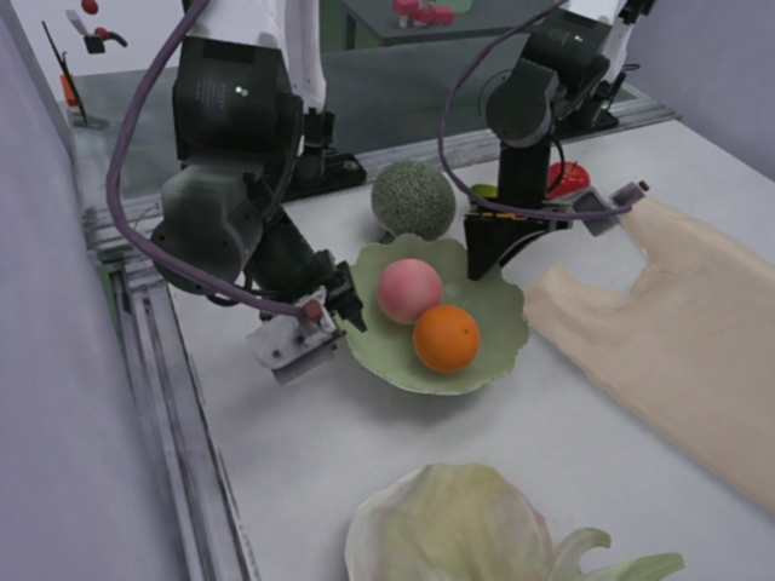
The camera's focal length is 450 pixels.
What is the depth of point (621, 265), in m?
0.693
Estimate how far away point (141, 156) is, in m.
0.730
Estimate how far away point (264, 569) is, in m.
0.388
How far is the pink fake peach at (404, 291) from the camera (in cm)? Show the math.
Actual span ~ 7.8 cm
Edges: (382, 310), (433, 268)
Span in the image = sqrt((433 - 382)**2 + (310 - 268)**2) = 66 px
Depth = focal length * actual span / span in the image = 450 * 7.8 / 66 = 53.2 cm
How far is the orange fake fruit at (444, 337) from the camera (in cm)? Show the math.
Actual span ~ 7.5 cm
Edges: (422, 314), (470, 363)
Span in the image = sqrt((470 - 422)**2 + (363 - 314)**2) = 69 px
Depth = focal length * actual span / span in the image = 450 * 7.5 / 69 = 48.9 cm
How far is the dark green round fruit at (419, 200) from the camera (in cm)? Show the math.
Actual span ~ 11.4 cm
Edges: (370, 203), (455, 199)
Span in the image = sqrt((455 - 370)**2 + (203 - 199)**2) = 85 px
Depth = focal length * actual span / span in the image = 450 * 11.4 / 85 = 60.4 cm
